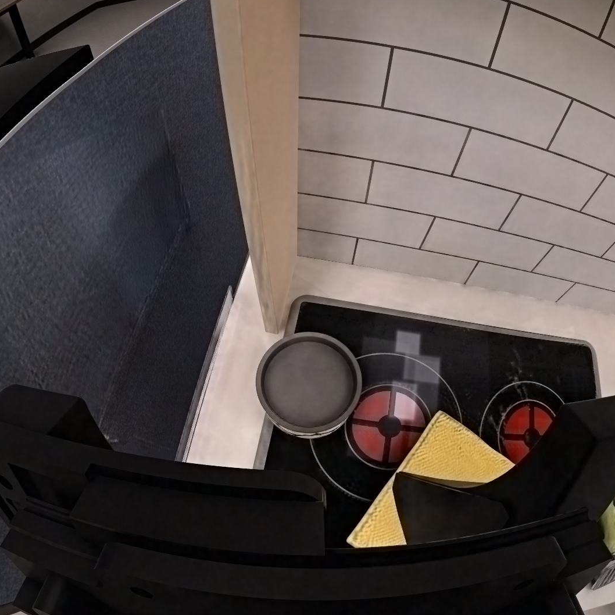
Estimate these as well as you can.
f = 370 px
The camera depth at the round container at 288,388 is 0.221 meters.
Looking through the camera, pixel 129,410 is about 0.485 meters away.
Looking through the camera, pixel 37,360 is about 0.268 meters away.
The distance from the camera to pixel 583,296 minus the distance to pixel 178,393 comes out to -0.442 meters.
